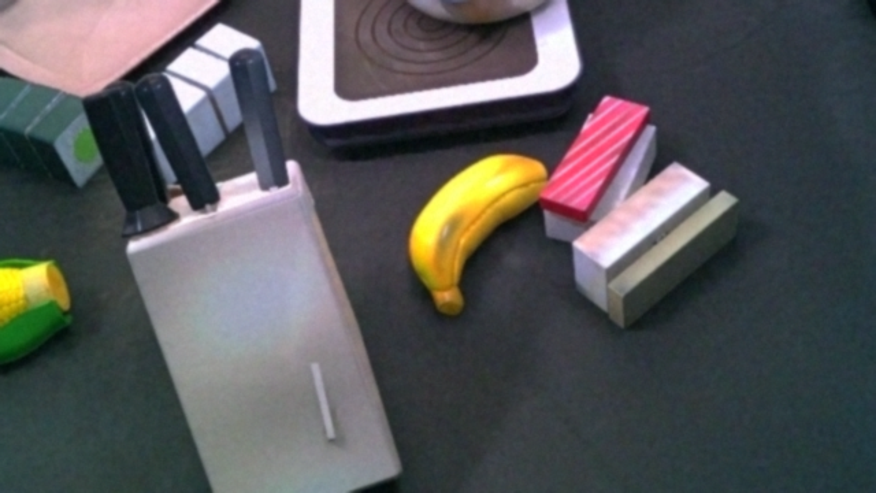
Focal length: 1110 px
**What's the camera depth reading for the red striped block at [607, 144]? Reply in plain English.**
About 21.5 inches.

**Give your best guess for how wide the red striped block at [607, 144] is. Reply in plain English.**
Roughly 1.0 inches.

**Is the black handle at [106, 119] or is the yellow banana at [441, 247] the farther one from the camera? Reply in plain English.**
The yellow banana is farther.

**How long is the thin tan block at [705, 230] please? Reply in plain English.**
Roughly 3.2 inches.

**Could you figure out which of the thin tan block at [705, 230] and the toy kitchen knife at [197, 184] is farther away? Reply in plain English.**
I'd go with the thin tan block.

